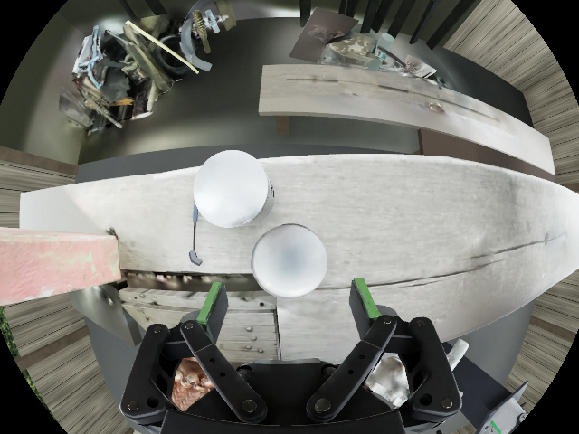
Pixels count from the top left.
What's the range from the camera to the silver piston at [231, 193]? 0.173 m
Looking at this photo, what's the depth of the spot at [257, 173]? 0.177 m
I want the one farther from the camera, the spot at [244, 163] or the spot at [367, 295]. the spot at [244, 163]
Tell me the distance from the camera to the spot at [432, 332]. 0.080 m
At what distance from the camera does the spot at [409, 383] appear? 0.074 m
